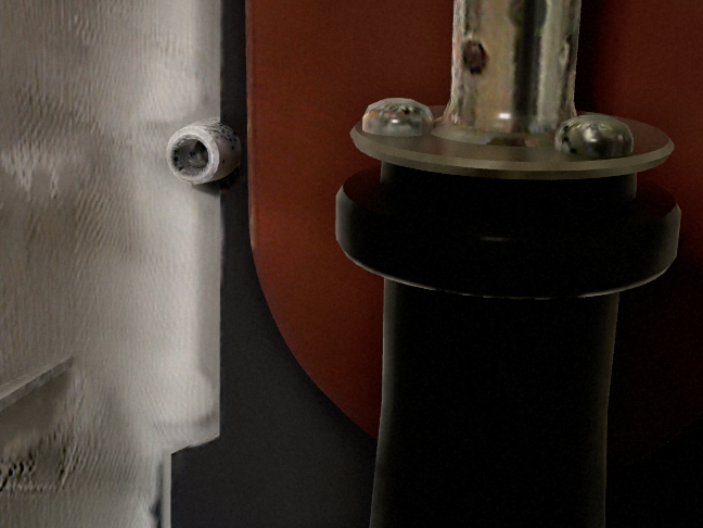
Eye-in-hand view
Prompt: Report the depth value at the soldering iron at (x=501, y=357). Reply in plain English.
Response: The camera's distance to the soldering iron at (x=501, y=357) comes out to 0.081m.

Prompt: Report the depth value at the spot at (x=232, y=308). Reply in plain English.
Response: The camera's distance to the spot at (x=232, y=308) comes out to 0.130m.

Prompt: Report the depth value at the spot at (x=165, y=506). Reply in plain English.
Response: The camera's distance to the spot at (x=165, y=506) comes out to 0.133m.

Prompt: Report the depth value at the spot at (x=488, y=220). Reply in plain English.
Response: The camera's distance to the spot at (x=488, y=220) comes out to 0.077m.

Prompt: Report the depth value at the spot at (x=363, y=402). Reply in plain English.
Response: The camera's distance to the spot at (x=363, y=402) comes out to 0.126m.

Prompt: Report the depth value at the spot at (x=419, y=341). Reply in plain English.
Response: The camera's distance to the spot at (x=419, y=341) comes out to 0.083m.

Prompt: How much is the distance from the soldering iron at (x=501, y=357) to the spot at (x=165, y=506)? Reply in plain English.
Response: As the crow flies, the soldering iron at (x=501, y=357) to the spot at (x=165, y=506) is 0.066m.

